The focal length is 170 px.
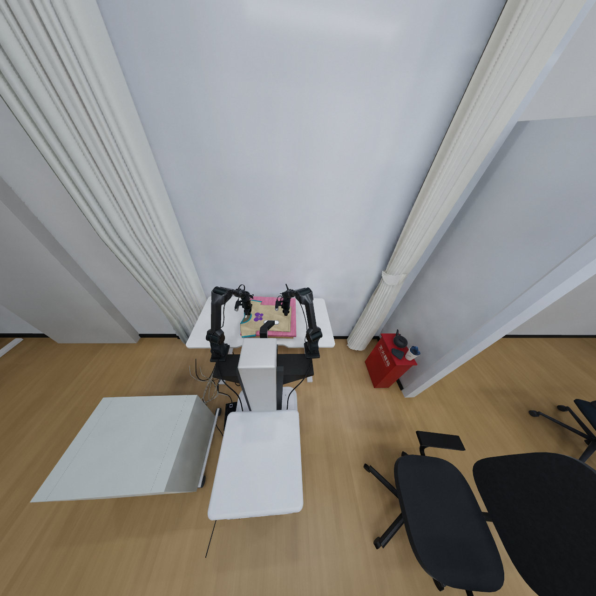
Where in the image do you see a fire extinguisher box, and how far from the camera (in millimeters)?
(382,362), 1816 millimeters

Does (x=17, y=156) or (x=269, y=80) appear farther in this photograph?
(x=17, y=156)

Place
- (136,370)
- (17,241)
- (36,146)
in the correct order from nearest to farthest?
(36,146) → (17,241) → (136,370)

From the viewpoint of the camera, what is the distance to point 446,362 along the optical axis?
144.2 cm

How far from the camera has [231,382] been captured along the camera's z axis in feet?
6.17

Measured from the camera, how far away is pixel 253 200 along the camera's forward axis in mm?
1240

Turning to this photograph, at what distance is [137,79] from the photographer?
856 mm

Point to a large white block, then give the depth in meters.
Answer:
[157,459], 0.964 meters

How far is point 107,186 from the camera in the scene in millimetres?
968

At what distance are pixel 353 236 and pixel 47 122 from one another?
1.75 meters

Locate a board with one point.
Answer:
[273, 334]

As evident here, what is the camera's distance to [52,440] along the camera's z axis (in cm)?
143.7

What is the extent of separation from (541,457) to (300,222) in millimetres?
1843

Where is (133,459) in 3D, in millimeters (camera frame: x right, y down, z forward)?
(-900, 887, 956)

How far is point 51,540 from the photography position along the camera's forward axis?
3.612 feet

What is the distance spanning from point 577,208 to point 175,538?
2.92 meters

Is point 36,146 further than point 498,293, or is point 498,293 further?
point 498,293

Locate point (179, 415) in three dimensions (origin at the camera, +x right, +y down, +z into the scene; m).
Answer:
(-0.762, 0.753, 1.121)

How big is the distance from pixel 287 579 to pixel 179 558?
67.9cm

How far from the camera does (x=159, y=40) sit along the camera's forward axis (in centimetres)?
78.7
